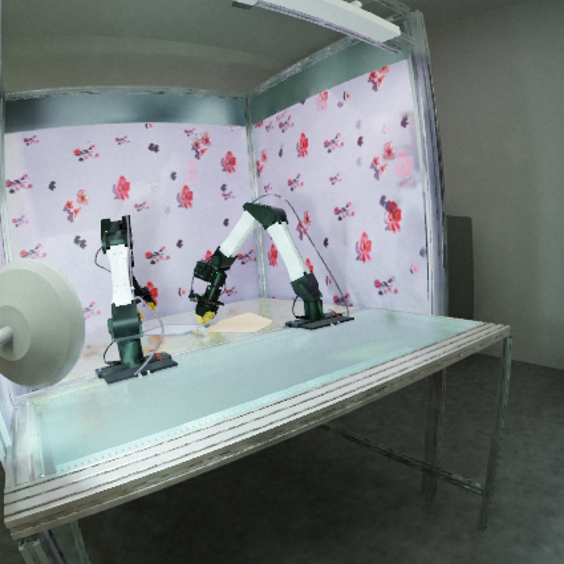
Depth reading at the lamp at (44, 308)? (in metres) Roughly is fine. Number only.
0.4
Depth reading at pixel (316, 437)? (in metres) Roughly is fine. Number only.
2.1
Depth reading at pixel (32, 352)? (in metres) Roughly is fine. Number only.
0.4
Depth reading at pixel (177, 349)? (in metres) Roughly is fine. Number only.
1.1
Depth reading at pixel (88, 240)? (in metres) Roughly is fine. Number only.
1.6
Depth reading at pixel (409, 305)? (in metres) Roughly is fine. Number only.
1.4
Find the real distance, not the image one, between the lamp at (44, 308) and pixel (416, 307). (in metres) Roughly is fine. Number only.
1.2
